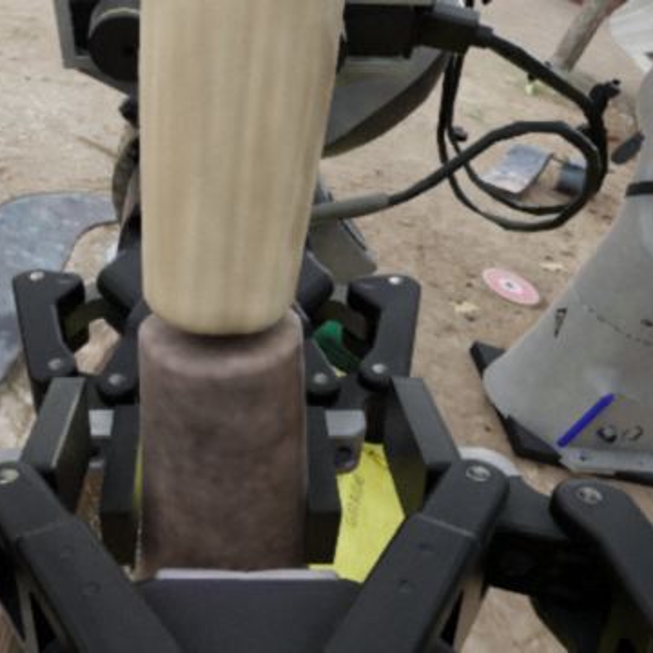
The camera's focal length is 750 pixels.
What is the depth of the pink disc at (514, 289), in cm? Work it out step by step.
True span: about 8.8 cm
Edges: (482, 270), (538, 303)
Span in the image = sqrt((538 - 482)^2 + (303 - 270)^2) = 65 px
Depth = focal length * true span / span in the image = 750 * 8.8 / 65 = 101.5 cm
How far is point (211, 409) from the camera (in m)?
0.159
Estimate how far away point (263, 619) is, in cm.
11.2
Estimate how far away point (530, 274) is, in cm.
111.6
